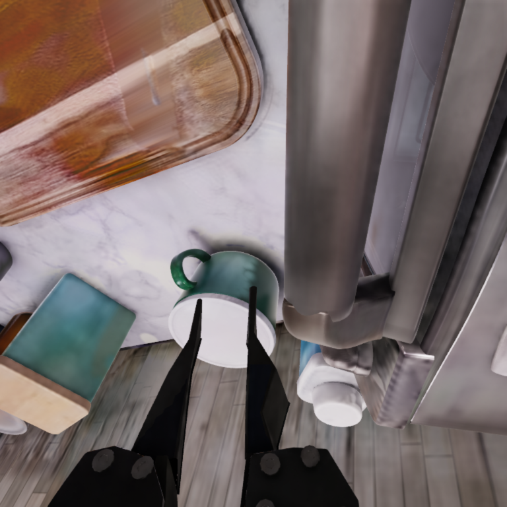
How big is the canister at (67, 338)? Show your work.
True size ~ 12.7 cm
Edges: (46, 378), (95, 288)
Size in pixels = sqrt((95 - 46)**2 + (378 - 288)**2) = 102 px
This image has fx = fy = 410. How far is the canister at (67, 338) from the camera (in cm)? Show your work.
Distance = focal length * true size / size in pixels = 410 * 12.7 / 102 = 51.0 cm
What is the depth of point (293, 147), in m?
0.121
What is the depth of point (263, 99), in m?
0.339
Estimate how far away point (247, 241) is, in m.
0.444
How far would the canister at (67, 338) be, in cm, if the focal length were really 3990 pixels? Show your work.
Distance = focal length * true size / size in pixels = 3990 * 12.7 / 102 = 496.8 cm
